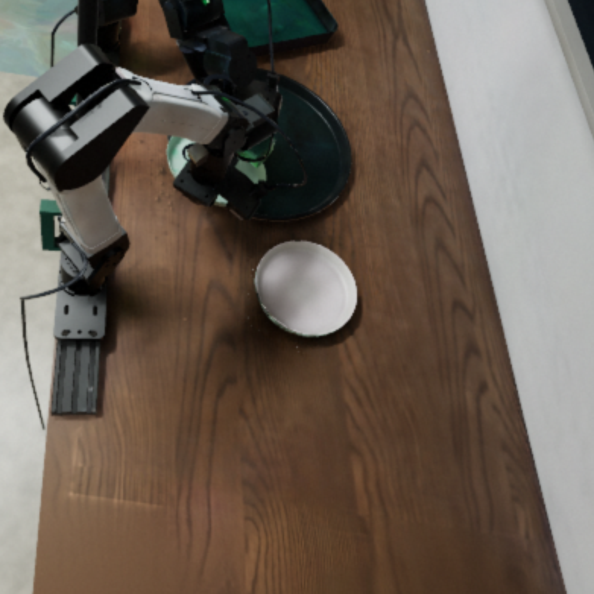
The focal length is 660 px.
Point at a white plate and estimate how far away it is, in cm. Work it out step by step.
Location: (287, 295)
Edges: (269, 251), (342, 324)
Apparent span = √((342 − 269)² + (324 − 251)²) = 103 px
Real span ≈ 18.3 cm
Depth = focal length × real span / apparent span = 660 × 18.3 / 103 = 117.3 cm
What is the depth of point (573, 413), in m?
1.10
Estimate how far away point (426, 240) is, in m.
1.34
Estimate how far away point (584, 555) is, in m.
1.06
